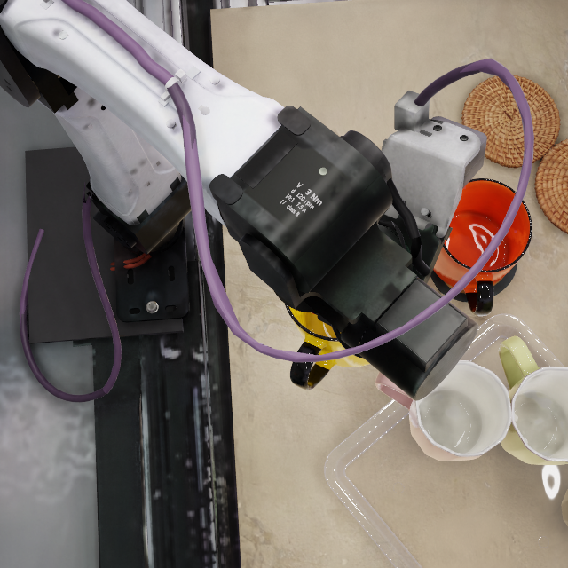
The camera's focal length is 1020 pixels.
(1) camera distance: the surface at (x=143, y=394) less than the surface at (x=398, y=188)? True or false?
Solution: False
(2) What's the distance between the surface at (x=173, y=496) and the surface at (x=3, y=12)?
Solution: 52.9 cm
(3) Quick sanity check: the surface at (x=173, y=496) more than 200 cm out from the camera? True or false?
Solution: False
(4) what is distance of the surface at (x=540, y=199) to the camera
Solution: 103.0 cm
